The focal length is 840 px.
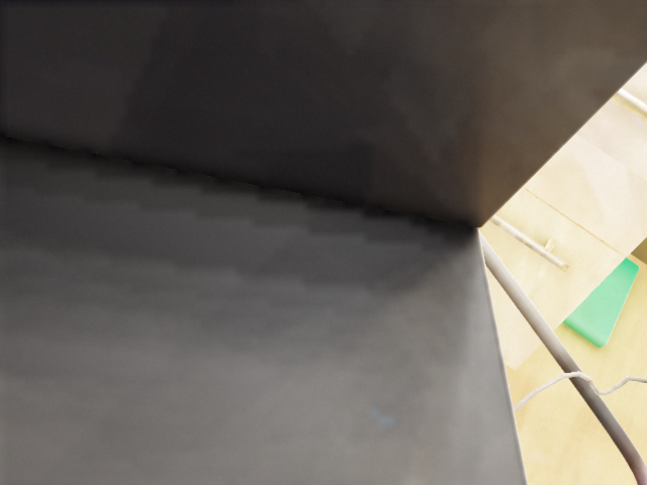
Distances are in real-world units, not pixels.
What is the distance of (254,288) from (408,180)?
74 mm

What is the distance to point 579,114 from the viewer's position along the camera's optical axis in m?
0.285

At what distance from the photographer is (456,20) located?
9.74 inches

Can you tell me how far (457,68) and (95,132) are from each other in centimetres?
12.9

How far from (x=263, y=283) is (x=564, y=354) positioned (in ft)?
1.567

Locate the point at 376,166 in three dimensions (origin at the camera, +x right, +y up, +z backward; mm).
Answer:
(20, 28, -314)

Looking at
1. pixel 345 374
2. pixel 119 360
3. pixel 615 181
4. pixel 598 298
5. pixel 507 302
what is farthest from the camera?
pixel 598 298

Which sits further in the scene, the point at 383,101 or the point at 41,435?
the point at 383,101

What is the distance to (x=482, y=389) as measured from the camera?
30.1 cm

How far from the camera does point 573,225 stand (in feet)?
3.727

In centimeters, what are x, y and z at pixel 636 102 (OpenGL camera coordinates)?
(25.0, 11.2, -67.3)

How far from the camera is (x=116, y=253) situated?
0.287 m

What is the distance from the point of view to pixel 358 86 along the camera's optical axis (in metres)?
0.274

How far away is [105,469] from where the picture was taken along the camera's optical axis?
0.241 meters

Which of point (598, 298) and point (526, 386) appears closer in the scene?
point (526, 386)

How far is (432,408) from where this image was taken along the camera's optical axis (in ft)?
0.949

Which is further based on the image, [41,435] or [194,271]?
[194,271]

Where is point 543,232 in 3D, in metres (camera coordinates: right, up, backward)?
(0.305, 0.013, -1.168)

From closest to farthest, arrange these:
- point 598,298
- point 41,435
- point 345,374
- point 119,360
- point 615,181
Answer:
point 41,435 < point 119,360 < point 345,374 < point 615,181 < point 598,298

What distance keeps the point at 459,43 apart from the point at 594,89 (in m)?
0.051

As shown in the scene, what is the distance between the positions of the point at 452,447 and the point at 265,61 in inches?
5.55

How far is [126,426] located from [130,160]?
0.108 m

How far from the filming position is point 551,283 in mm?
1211
